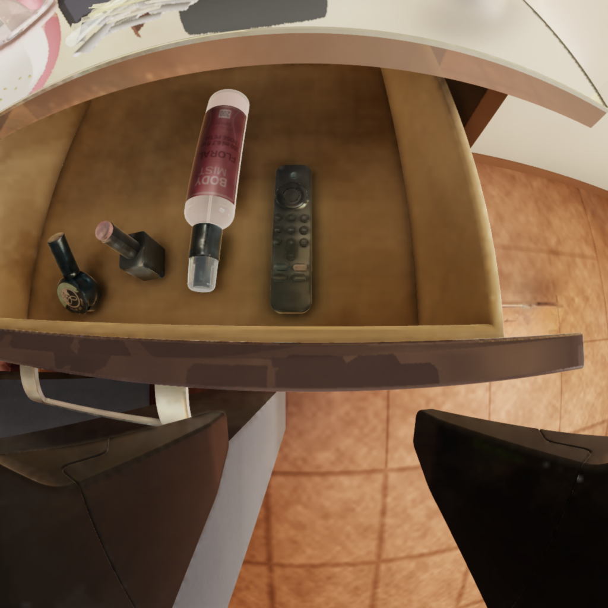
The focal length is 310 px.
Point (183, 434) is at a depth of 5 centimeters.
The range from the camera to the gel bottle seen at (138, 267) is 24 centimeters.
The black nail polish bottle seen at (84, 287) is at a depth of 24 centimeters.
The camera sees the remote control seen at (285, 231) at a depth of 27 centimeters.
The tall bottle seen at (217, 178) lies at roughly 25 centimeters from the camera.
The camera's distance to point (384, 109) comes out to 31 centimeters.
